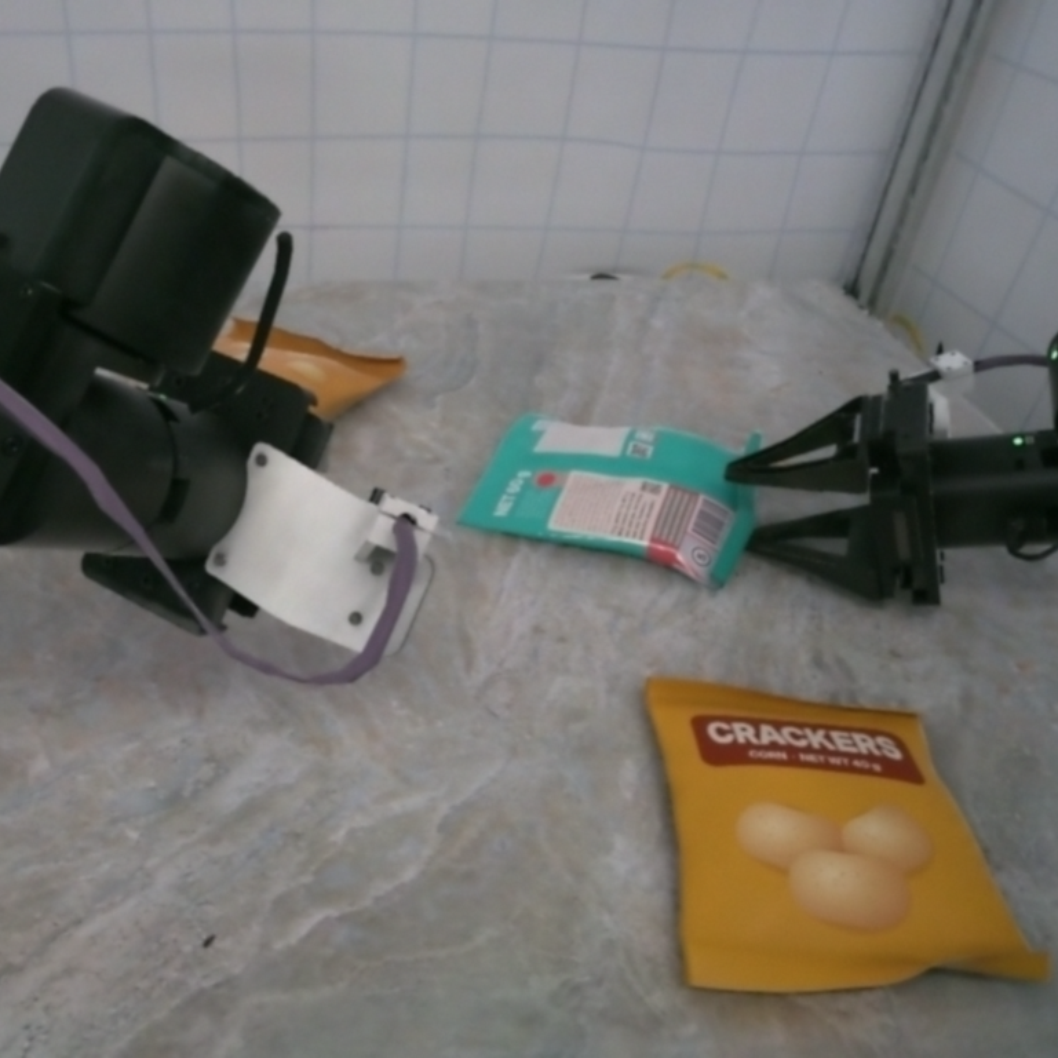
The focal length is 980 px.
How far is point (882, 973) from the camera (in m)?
0.350
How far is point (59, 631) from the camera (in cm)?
49.7
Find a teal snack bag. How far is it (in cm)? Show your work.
Pixel: (586, 469)
Edges: (497, 449), (756, 515)
Apparent size = √((756 − 497)² + (515 − 449)²) = 267 px
Actual size ≈ 16.4 cm
Distance from the camera = focal length × actual size / apparent size = 980 × 16.4 / 267 = 60.2 cm
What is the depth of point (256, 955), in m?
0.365
